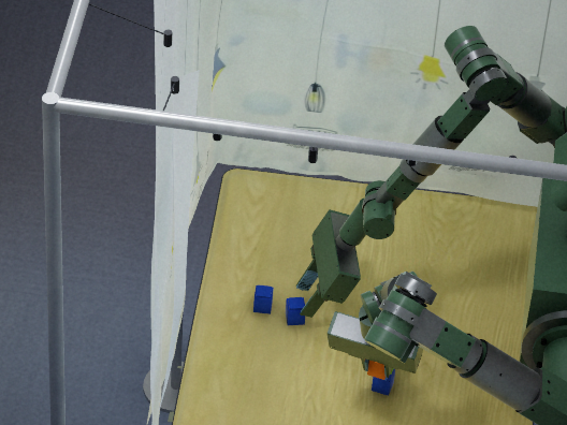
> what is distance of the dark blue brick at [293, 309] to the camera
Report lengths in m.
Approximately 4.49 m.
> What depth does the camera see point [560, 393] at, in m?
That's 3.81 m.
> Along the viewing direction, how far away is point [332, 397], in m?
Somewhere near 4.40 m.
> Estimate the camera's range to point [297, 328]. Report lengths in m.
4.51 m from the camera.
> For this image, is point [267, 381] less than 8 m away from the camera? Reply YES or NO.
YES
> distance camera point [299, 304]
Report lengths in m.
It's 4.49 m away.
